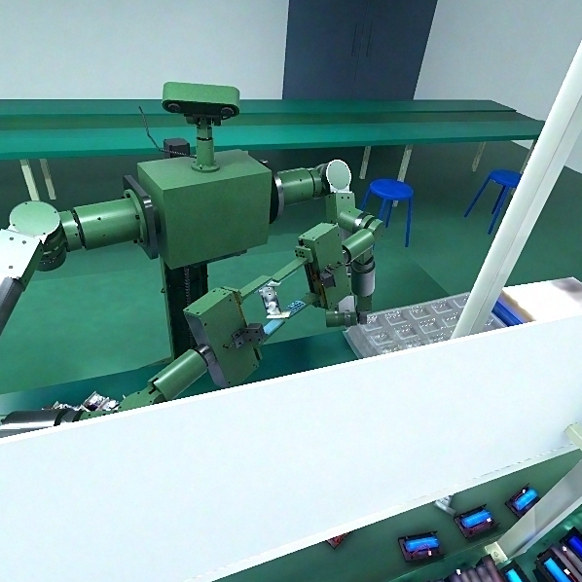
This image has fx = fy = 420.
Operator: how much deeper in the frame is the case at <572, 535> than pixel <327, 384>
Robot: 488 mm
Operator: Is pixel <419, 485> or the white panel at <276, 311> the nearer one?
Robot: pixel <419, 485>
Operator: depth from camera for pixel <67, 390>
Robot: 1076 mm
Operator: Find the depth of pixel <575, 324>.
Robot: 490 mm
